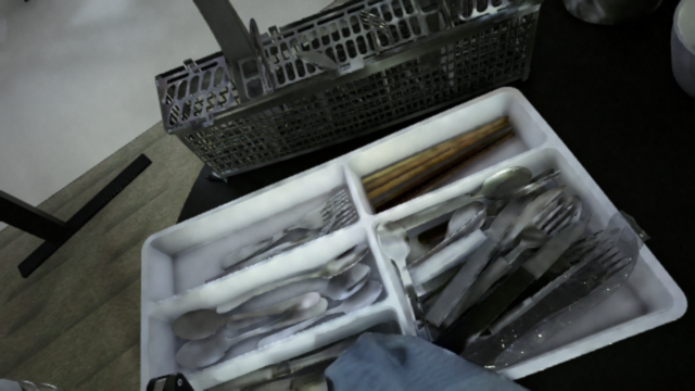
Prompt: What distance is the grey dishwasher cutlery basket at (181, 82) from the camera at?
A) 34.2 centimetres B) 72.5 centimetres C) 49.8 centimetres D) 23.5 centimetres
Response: C) 49.8 centimetres

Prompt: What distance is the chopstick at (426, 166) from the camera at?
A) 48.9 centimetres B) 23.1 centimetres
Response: A) 48.9 centimetres

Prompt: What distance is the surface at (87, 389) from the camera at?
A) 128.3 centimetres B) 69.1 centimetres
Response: A) 128.3 centimetres

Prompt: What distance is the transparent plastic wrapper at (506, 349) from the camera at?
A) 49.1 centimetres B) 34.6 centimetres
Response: B) 34.6 centimetres

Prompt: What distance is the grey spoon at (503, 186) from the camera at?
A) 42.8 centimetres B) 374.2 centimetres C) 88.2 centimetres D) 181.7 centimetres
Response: A) 42.8 centimetres

